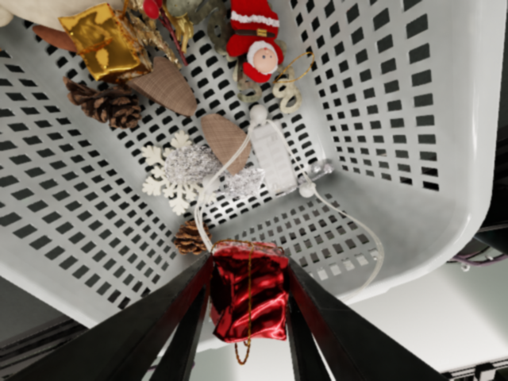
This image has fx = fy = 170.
lateral/vertical alignment correction for the white ornament at (256,113)
Give it in cm. Answer: Needs 0.5 cm to the right and 8.2 cm up to point at the white ornament at (256,113).
To line the hand up with the red santa ornament at (255,22), how far left or right, and how far up or down (cm)? Answer: Translate 0.4 cm to the right and 14.2 cm up.
the 3d offset from hand to the gold gift box ornament at (98,42) in hand frame
Give it in cm. Answer: Go 9.8 cm to the left, 12.2 cm up and 6.2 cm forward.
How far left/right, up/down and in/out from the fingertips is the light grey plastic basket at (467,169) (cm)? Answer: Estimate: 10.9 cm to the right, 5.0 cm up and 1.0 cm forward.
